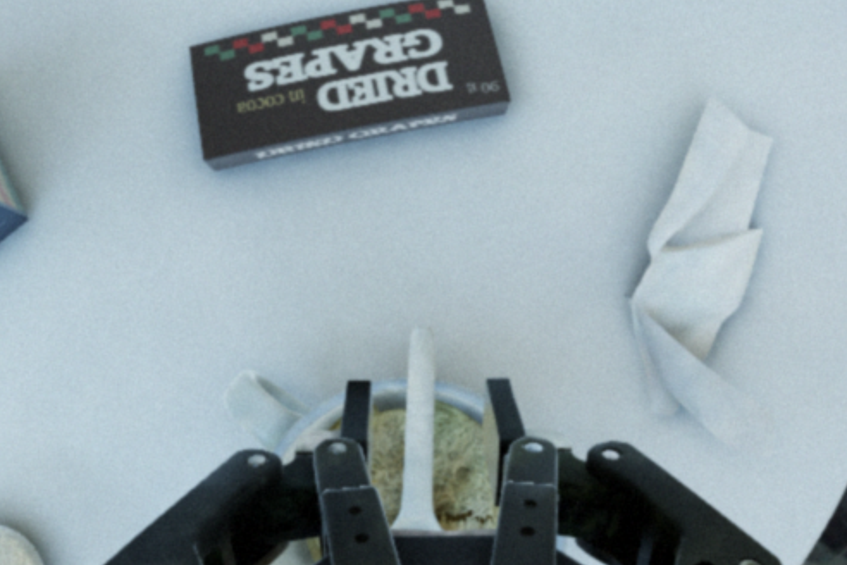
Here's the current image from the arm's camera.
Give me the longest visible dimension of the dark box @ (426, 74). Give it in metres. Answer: 0.154 m
